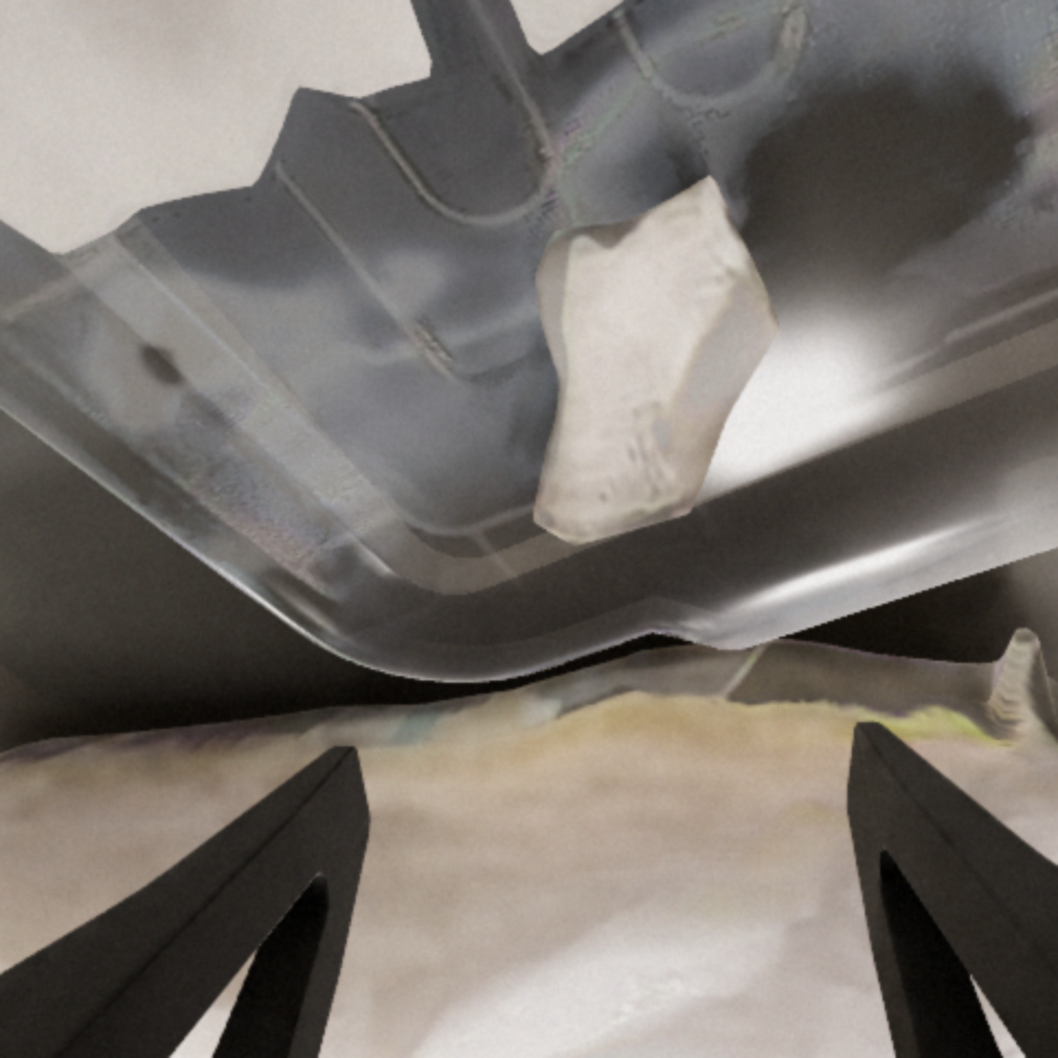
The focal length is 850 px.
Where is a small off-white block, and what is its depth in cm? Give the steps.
Position in the image: (648, 347)
Edges: (553, 359), (761, 361)
Apparent size = √((761 − 553)² + (361 − 359)²) = 208 px
True size ≈ 3.9 cm
Depth = focal length × true size / apparent size = 850 × 3.9 / 208 = 15.9 cm
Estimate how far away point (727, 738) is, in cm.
18.1
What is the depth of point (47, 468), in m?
0.21
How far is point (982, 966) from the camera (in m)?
0.07
